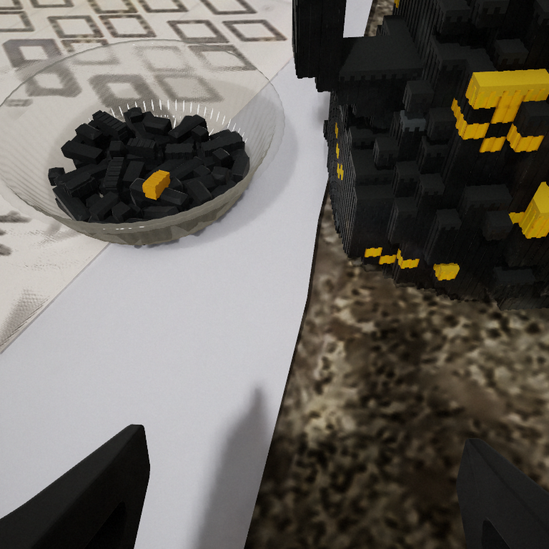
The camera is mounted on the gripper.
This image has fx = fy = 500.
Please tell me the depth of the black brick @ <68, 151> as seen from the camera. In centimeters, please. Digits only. 26.9
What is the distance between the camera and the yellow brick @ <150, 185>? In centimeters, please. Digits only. 23.8
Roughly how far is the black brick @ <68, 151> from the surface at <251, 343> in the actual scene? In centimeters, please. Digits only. 14.7
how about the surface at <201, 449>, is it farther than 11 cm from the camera Yes.
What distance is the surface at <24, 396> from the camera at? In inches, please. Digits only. 8.4
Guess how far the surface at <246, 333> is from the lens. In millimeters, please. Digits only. 227
